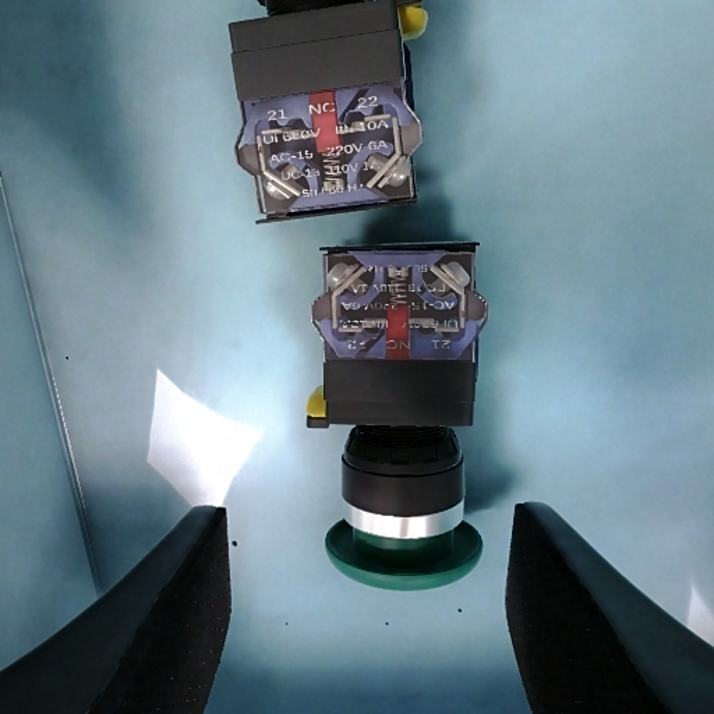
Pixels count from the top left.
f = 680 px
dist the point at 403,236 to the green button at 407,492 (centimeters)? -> Around 6.2 cm.
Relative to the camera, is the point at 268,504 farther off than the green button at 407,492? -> Yes.
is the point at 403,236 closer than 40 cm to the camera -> Yes.
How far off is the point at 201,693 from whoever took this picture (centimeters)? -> Around 10.6 cm.
